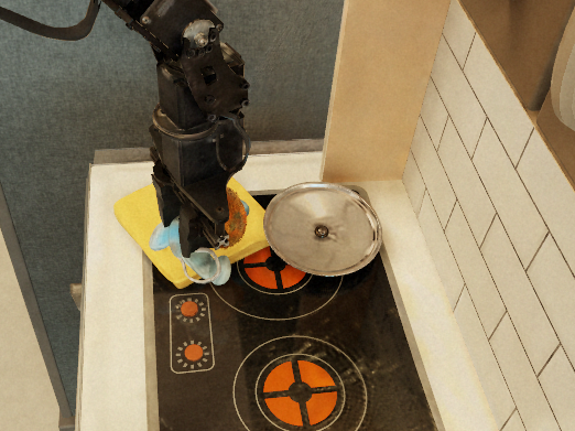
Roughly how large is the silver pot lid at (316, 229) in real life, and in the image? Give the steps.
Physical size ~ 9.6 cm
Edges: (263, 229), (382, 229)
Apparent size = 382 - 263 = 119 px
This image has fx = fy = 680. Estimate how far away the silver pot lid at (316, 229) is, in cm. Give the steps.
Distance = focal length * physical size / apparent size = 680 * 9.6 / 119 = 54.9 cm
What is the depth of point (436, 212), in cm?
53.8
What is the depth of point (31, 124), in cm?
74.7
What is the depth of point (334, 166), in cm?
59.4
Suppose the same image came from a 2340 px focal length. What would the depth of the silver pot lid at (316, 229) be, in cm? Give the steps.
Distance = focal length * physical size / apparent size = 2340 * 9.6 / 119 = 188.8 cm
